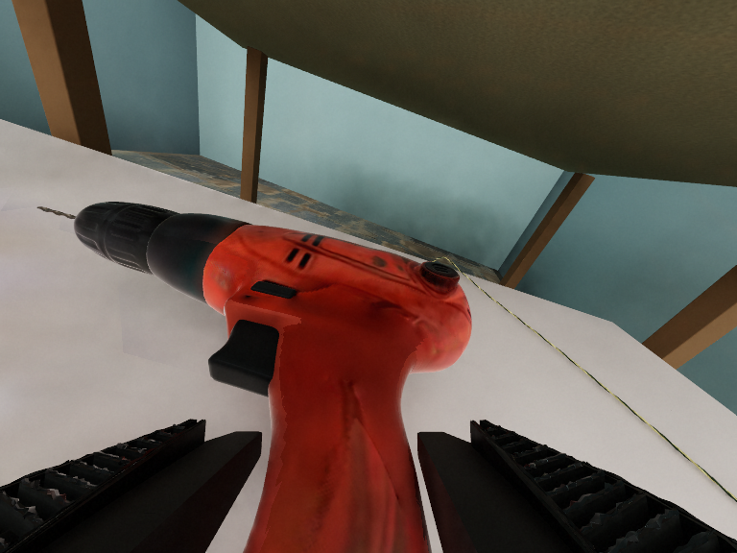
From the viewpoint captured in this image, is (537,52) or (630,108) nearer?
(537,52)

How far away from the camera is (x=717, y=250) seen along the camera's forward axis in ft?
2.822

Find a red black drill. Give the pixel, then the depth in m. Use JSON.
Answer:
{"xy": [293, 345], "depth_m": 0.089}

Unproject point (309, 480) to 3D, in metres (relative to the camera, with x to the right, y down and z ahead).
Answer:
(-0.014, 0.048, 0.054)

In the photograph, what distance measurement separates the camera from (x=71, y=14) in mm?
416

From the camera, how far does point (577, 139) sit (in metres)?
0.648

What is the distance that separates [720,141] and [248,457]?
0.788 metres

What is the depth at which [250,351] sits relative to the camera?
0.088 m

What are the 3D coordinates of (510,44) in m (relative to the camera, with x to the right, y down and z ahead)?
(0.214, -0.350, 0.350)

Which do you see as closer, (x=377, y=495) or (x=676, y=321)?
(x=377, y=495)

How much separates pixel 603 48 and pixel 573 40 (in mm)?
37

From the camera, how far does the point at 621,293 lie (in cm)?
113.9

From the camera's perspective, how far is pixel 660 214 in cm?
110.4

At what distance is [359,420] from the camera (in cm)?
6.7

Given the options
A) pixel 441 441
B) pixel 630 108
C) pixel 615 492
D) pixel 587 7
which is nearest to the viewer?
pixel 615 492

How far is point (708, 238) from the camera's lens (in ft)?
2.943

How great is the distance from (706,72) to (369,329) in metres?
0.507

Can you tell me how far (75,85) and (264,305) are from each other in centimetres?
73.5
